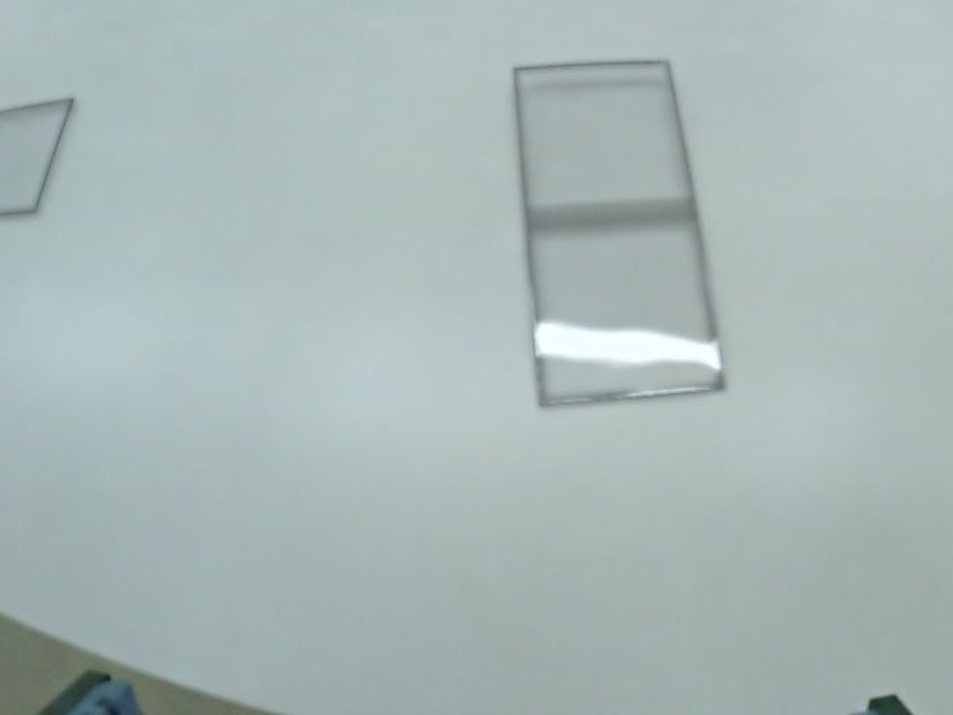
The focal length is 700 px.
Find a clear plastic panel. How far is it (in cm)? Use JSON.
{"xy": [592, 229], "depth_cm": 19.5}
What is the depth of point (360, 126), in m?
0.21
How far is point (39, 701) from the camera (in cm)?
77.3
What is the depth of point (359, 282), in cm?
19.5
